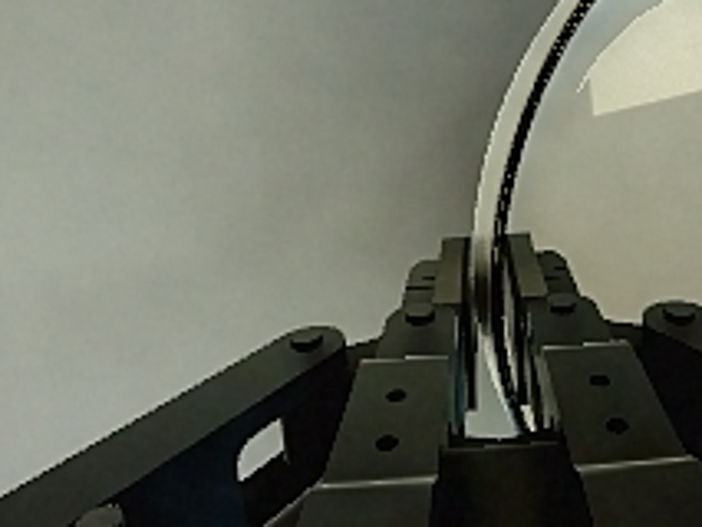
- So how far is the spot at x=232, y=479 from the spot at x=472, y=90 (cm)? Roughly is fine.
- Straight line: 12 cm.
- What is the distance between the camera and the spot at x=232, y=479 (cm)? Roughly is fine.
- Looks like 10 cm.
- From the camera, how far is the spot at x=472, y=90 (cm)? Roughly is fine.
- 18 cm.
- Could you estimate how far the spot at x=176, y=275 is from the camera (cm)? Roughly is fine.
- I'd say 16 cm.
